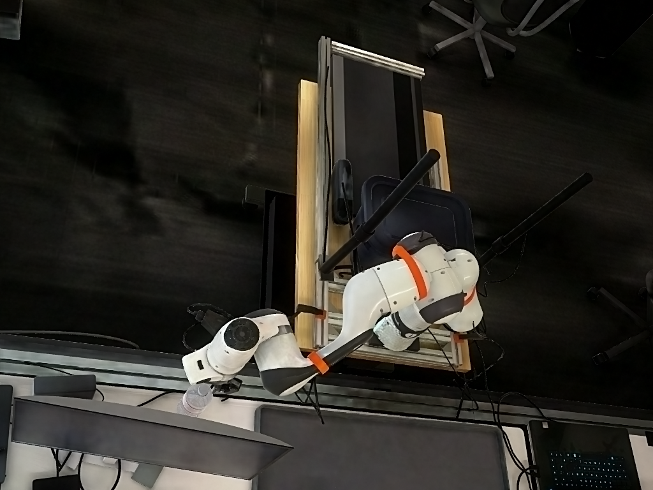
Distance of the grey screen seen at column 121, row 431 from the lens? 1.45 metres.
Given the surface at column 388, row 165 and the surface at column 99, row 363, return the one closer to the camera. The surface at column 99, row 363.
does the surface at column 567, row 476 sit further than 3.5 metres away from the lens No.
